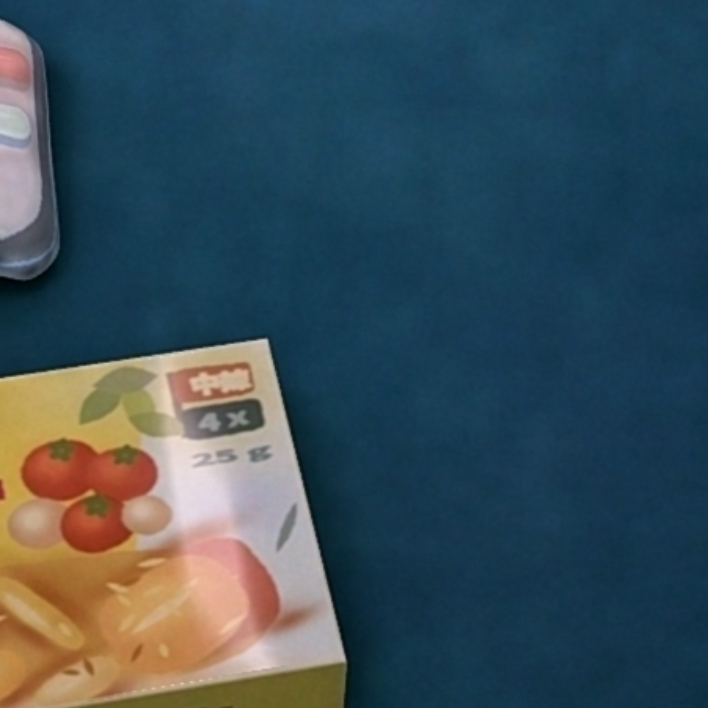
Operator: I need to know if the yellow curry box at (10, 553) is closer than 800 mm to the camera.
[A] Yes
[B] No
Robot: A
Operator: In three-dimensional space, how far apart are the yellow curry box at (10, 553) and pixel (390, 71)?
[A] 74 mm
[B] 158 mm
[C] 340 mm
Robot: B
Operator: Pixel (269, 123) — depth?
[A] 1317 mm
[B] 691 mm
Robot: B
